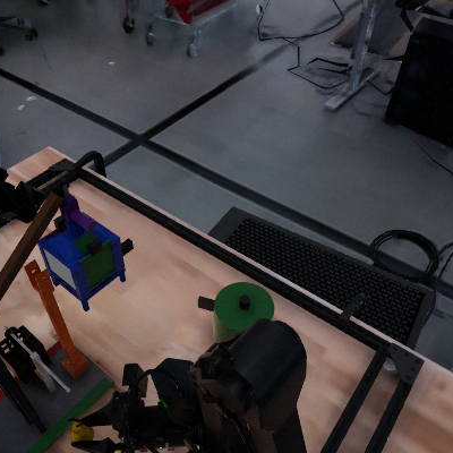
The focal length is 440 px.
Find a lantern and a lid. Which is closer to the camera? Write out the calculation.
Lantern: at (63, 253), depth ≈ 61.5 cm
Lid: at (240, 314), depth ≈ 76.8 cm
Comparison: 61.5 < 76.8
Closer: lantern
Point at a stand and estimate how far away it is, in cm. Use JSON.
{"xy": [44, 422], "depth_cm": 72.3}
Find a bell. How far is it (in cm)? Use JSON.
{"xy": [76, 434], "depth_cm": 64.0}
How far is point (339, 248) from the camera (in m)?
2.140
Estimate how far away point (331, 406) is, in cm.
75.3
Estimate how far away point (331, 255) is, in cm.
122.3
